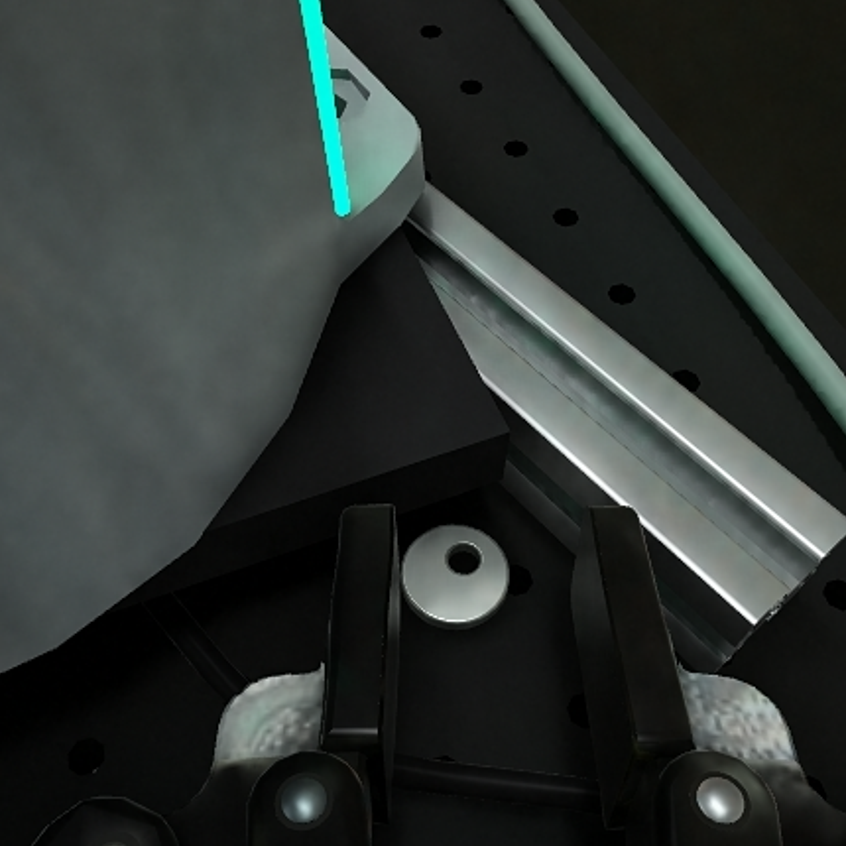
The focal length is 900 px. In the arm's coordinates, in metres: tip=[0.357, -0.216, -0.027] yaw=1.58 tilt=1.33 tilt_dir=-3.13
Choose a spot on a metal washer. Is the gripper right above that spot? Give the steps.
Metal washer: at (469, 601)
Where the gripper would land: (476, 611)
Gap right in the image ~ -0.001 m
Gap up in the image ~ 0.002 m
Image right, in the arm's axes = (cos(yaw), sin(yaw)) = (cos(1.58), sin(1.58)) = (-0.009, 1.000)
Image up, in the arm's axes = (-sin(yaw), cos(yaw)) = (-1.000, -0.009)
Move = gap right * image right + gap up * image up = -0.001 * (-0.009, 1.000) + 0.002 * (-1.000, -0.009) = (-0.002, -0.001) m
Target = tip + move = (0.357, -0.216) + (-0.002, -0.001) = (0.355, -0.217) m
Length of the move = sqrt((-0.002)**2 + (-0.001)**2) = 0.002 m
Lined up (within 0.02 m)? 0.002 < 0.02, so yes
